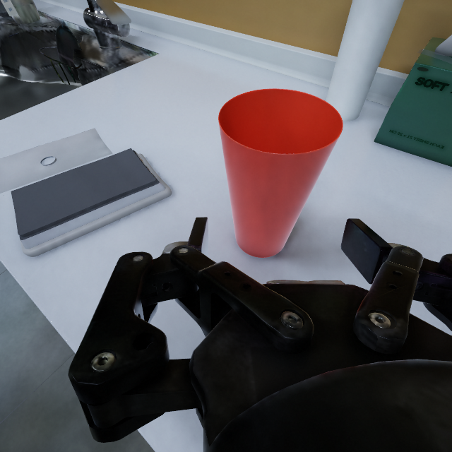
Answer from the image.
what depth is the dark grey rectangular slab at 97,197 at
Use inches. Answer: 12.4 inches.
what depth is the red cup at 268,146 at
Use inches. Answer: 9.8 inches.
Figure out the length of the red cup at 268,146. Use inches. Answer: 4.7 inches.
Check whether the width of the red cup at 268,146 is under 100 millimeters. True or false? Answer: True.
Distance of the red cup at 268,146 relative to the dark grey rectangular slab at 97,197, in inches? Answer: 8.3 inches.
